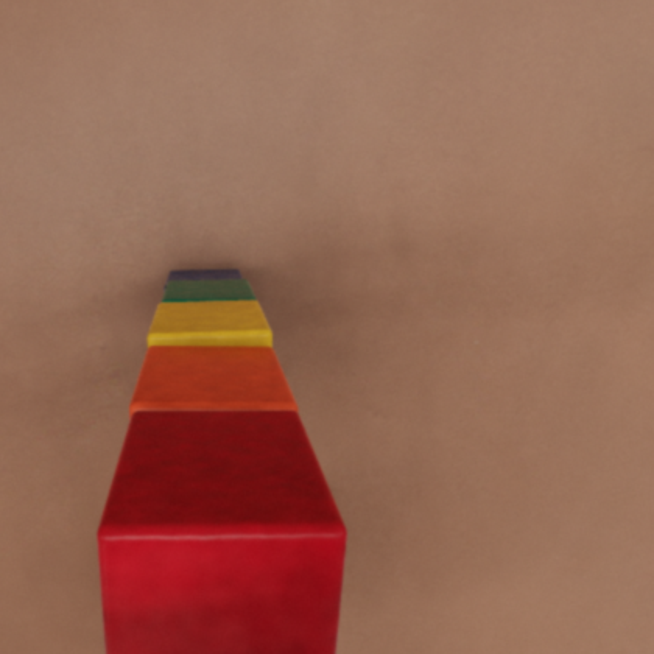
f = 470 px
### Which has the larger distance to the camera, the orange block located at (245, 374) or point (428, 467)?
My answer is point (428, 467).

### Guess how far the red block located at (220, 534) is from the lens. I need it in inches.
The depth is 3.5 in.

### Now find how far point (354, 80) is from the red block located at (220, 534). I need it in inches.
Roughly 11.9 in.

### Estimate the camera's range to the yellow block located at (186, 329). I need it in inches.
I'd say 7.1 in.

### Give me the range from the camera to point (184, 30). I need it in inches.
It's roughly 10.6 in from the lens.

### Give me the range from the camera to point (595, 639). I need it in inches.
I'd say 20.8 in.

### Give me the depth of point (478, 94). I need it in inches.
Depth: 13.3 in.

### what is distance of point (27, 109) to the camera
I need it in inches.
Roughly 10.0 in.

